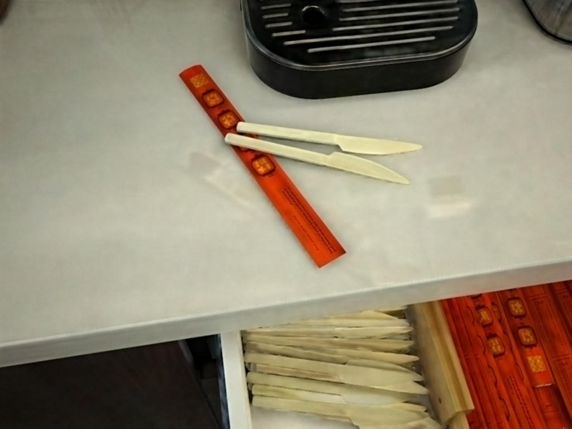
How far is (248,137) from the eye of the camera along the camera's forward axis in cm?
47.4

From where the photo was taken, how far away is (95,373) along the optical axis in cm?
52.1

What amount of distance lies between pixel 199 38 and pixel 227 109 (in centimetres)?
9.7

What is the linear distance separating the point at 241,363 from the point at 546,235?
249 mm

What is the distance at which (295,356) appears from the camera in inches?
20.62

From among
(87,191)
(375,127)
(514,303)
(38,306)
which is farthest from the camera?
(514,303)

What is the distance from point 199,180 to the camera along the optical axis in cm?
46.4

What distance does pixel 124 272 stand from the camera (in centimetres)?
42.2

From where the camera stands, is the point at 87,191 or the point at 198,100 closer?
the point at 87,191

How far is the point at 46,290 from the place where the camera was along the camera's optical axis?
41.5cm

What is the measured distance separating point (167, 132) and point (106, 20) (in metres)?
0.152

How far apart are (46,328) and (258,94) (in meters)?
0.252

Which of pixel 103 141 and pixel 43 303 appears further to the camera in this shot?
pixel 103 141

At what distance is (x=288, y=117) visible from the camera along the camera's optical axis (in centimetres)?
49.7

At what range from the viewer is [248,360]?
519mm

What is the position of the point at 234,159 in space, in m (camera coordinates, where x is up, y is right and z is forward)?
(0.044, -0.041, 0.474)

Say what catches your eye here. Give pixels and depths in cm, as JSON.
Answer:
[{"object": "cream disposable knife", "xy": [337, 157], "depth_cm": 47.0}, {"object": "disposable knives", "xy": [322, 342], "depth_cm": 52.1}, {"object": "red packet", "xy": [511, 296], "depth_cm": 54.5}]

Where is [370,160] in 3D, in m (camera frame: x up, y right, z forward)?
(0.044, 0.067, 0.474)
